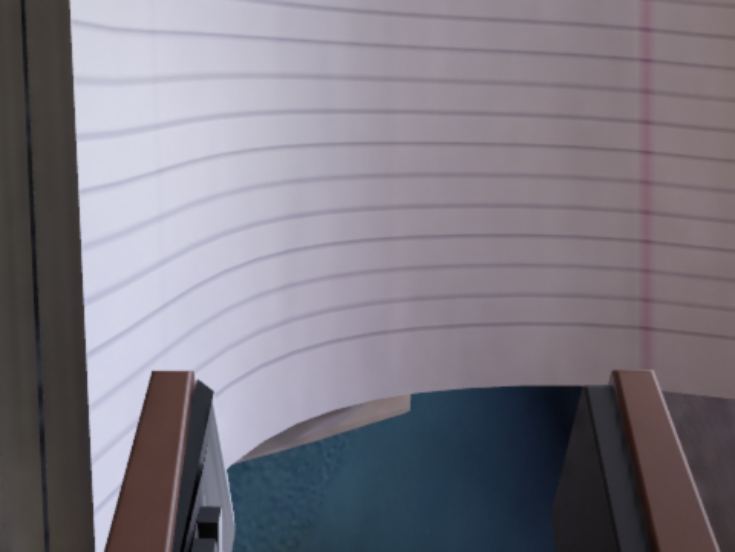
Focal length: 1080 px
Input: What's the distance from my viewpoint to the surface at (x=2, y=54) in cm?
Output: about 16.4 cm
Input: If I drew a straight line from the surface at (x=78, y=175) to the surface at (x=86, y=98), how long would it be in cm?
Output: about 1.2 cm
Input: How far into the scene is the surface at (x=513, y=273), counting from the camera in cm?
Output: about 28.9 cm
Input: 7 cm: is the surface at (x=86, y=98) farther than that from the camera? True or false?
Output: true
